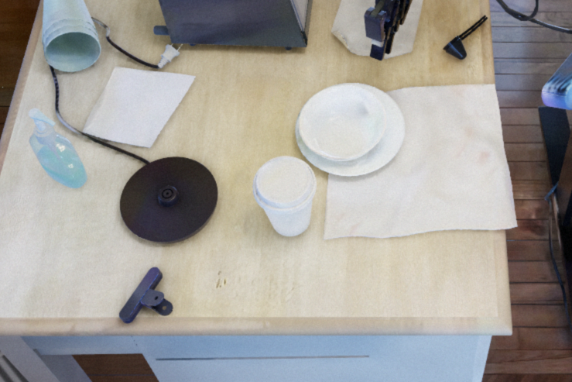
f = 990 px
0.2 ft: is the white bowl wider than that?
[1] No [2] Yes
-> 2
